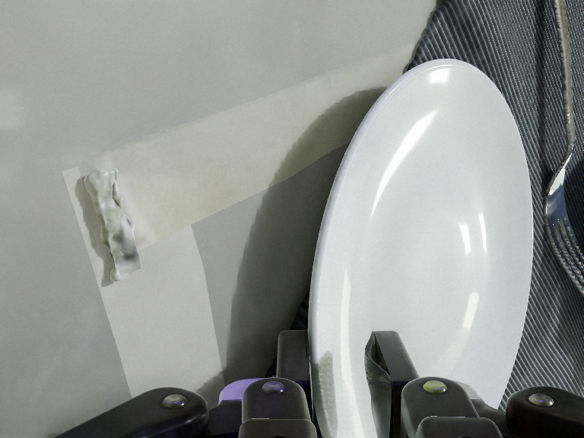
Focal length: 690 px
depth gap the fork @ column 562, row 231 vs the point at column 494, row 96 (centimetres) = 9
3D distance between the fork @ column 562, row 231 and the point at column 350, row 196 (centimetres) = 19
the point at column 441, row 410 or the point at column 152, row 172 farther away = point at column 152, row 172
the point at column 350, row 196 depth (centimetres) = 18
